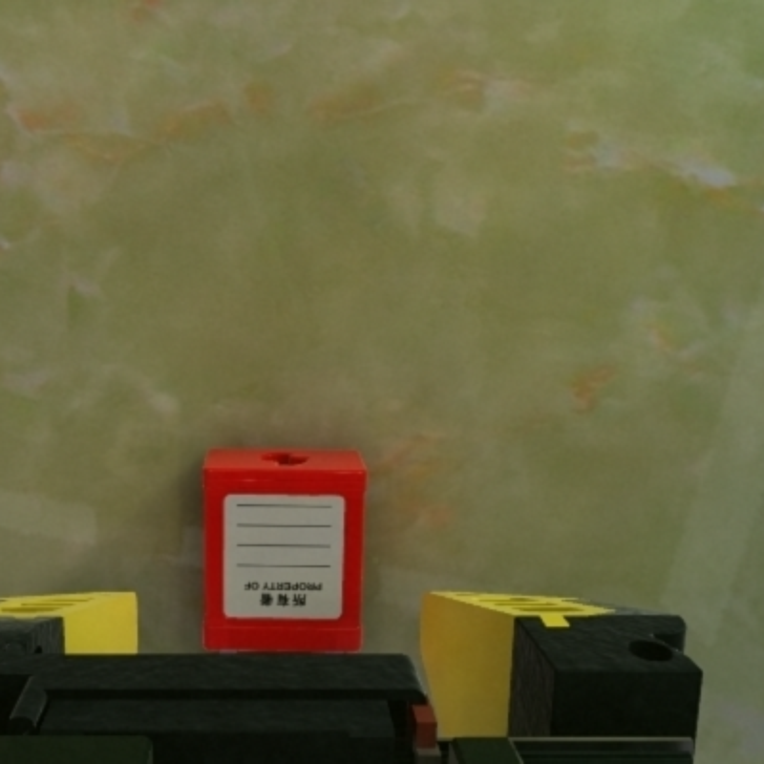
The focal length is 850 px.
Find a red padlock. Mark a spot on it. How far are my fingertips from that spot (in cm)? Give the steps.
Where the fingertips would meet: pixel (278, 619), depth ≈ 19.1 cm
Red padlock: pixel (279, 587), depth ≈ 20.0 cm
Forward = object depth - fingertip depth = 20.0 - 19.1 = 0.9 cm
Right of the fingertips ≈ 0.0 cm
Down from the fingertips ≈ -0.5 cm
Straight-line distance = √(forward² + right² + down²) = √(0.9² + 0.0² + (-0.5)²) = 1.0 cm
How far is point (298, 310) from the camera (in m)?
0.209
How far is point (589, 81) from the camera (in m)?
0.199
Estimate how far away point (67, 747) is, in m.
0.092
